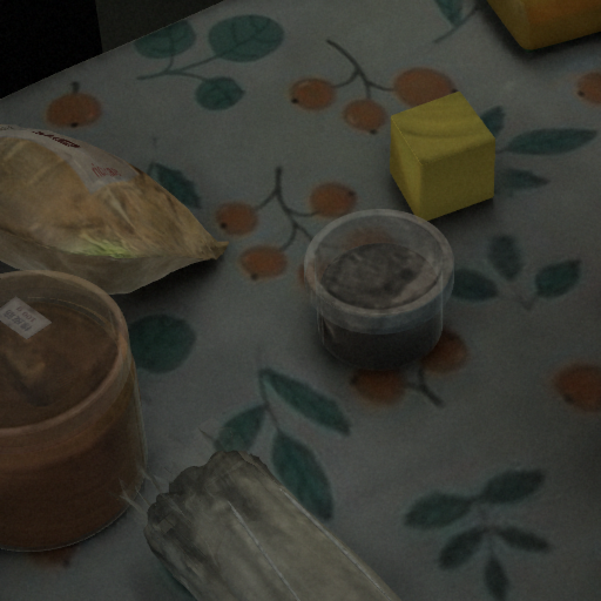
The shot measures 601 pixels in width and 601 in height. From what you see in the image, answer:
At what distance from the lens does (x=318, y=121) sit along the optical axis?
3.160 ft

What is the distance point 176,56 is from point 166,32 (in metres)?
0.019

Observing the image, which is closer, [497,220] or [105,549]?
[105,549]

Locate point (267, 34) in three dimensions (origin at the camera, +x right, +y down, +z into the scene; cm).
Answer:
(-1.5, -12.2, 100.2)

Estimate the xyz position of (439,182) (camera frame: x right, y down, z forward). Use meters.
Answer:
(0.058, -0.049, 0.903)

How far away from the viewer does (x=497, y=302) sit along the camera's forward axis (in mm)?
886

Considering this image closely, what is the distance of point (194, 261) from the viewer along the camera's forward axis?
2.911ft

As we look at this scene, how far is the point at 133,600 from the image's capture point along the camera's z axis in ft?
2.604

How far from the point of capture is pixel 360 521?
0.813 m

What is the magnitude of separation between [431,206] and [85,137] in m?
0.160

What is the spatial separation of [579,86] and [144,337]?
0.235 m

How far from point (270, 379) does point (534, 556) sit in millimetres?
132

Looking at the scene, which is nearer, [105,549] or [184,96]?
[105,549]

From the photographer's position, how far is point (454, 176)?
0.905 metres

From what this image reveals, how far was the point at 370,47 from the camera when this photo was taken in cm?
99.5

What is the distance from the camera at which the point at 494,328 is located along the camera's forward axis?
2.876 feet

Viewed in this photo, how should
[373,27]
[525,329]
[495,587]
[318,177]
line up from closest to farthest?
[495,587] < [525,329] < [318,177] < [373,27]
